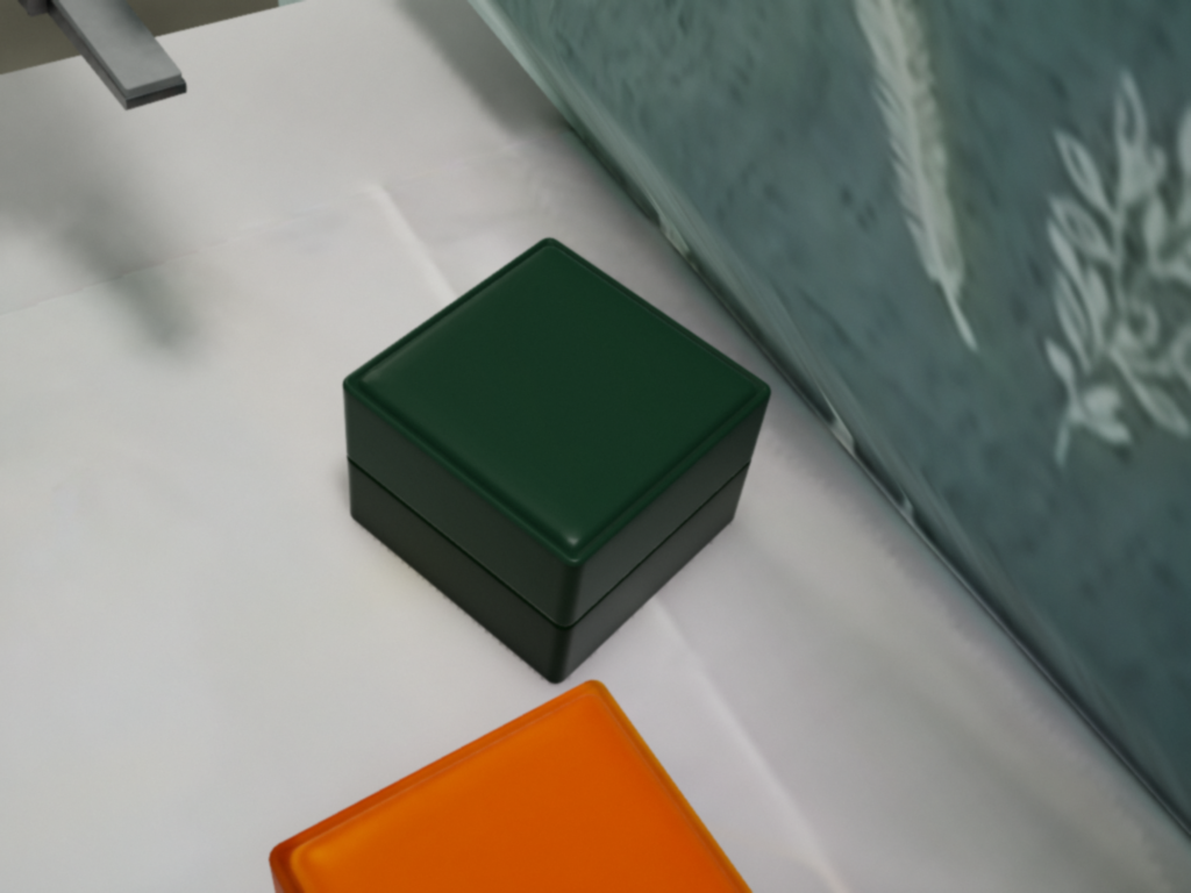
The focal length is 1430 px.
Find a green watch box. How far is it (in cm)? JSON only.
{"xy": [564, 531], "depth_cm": 43.4}
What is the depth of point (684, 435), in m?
0.462
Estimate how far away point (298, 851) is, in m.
0.365
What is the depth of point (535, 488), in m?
0.442
